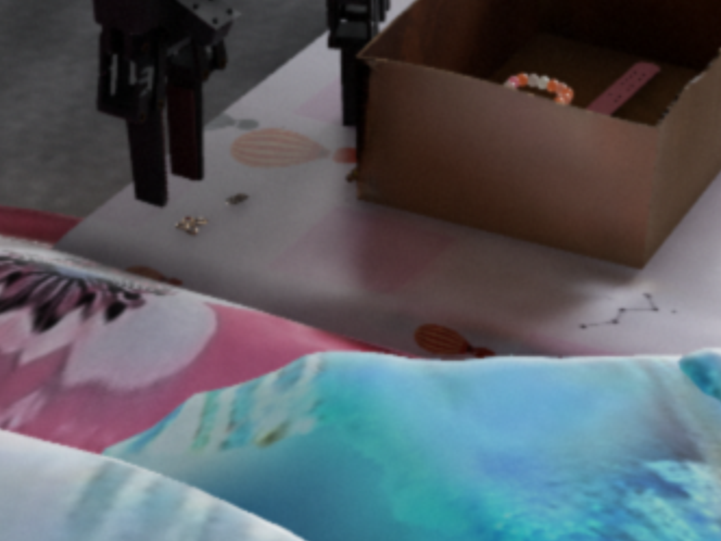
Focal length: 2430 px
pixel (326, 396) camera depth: 1.17 m
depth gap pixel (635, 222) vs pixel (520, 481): 0.56 m
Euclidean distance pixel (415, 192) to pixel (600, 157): 0.15 m
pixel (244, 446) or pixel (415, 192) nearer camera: Pixel (244, 446)
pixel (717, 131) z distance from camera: 1.72 m
